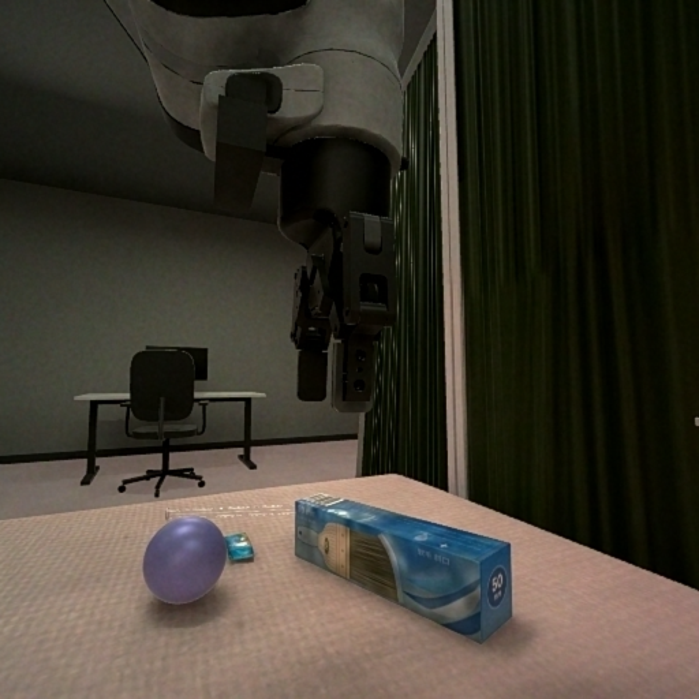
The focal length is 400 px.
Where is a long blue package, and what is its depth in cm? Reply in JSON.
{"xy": [381, 554], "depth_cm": 33.4}
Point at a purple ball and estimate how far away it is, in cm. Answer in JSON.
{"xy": [187, 548], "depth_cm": 30.9}
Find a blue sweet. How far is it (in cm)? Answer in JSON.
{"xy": [243, 550], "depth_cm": 40.4}
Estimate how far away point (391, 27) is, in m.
0.26
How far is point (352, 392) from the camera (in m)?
0.21
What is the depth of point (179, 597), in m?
0.30
